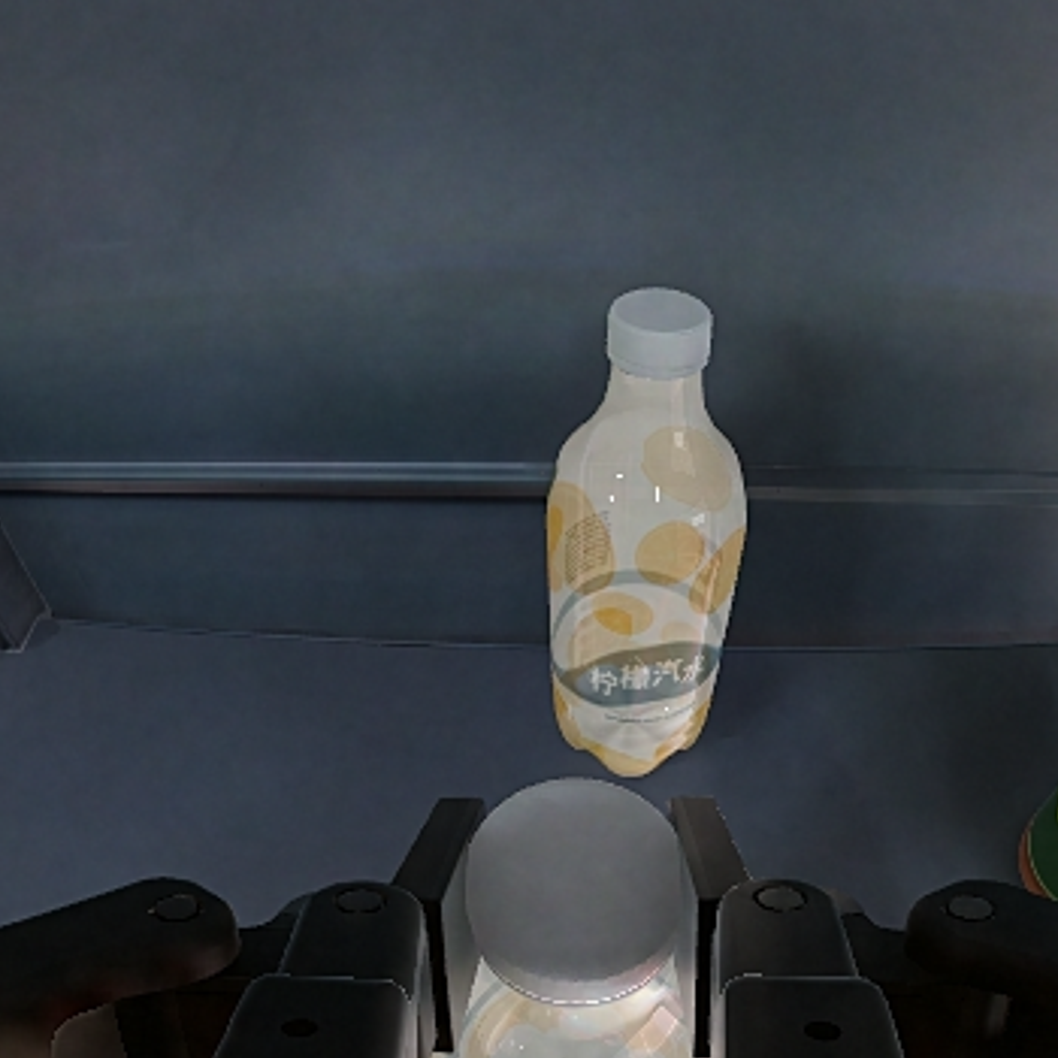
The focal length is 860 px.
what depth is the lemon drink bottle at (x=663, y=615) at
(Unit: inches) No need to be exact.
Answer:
Roughly 11 inches.
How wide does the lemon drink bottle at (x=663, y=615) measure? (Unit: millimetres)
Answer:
I'd say 64 millimetres.
